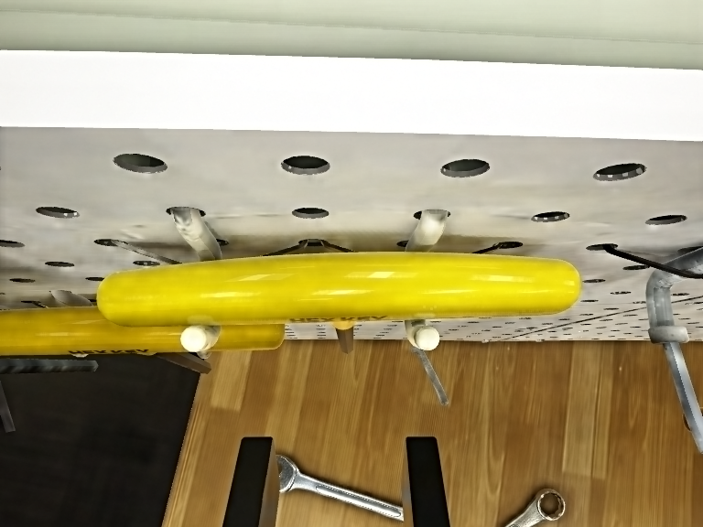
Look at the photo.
the wrench at (296, 477) left-right relation to gripper: Left
the surface at (103, 220) left-right relation to gripper: Left
the surface at (222, 439) left-right relation to gripper: Left
the surface at (179, 198) left-right relation to gripper: Left
fingertip plane to the wrench at (296, 477): 18.0 cm
